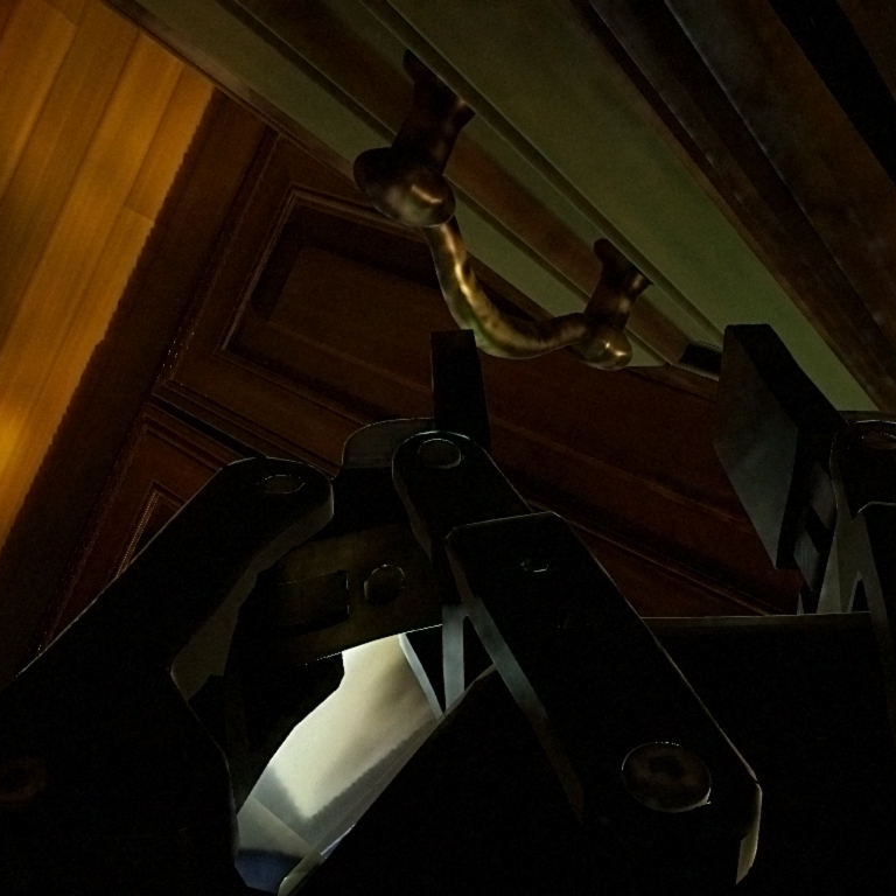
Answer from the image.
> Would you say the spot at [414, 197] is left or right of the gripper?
Left.
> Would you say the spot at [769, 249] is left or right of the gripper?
Right.
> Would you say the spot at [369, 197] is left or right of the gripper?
Left.
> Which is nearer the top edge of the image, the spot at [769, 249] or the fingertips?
The spot at [769, 249].
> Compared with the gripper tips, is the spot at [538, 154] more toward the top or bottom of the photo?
Top.
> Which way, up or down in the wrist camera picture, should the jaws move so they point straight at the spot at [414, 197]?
Up.
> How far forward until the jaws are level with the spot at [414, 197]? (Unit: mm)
Approx. 21 mm.
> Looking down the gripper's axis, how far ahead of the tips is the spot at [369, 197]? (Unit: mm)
Approx. 26 mm.
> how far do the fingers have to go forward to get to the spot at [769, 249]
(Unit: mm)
Approx. 16 mm.
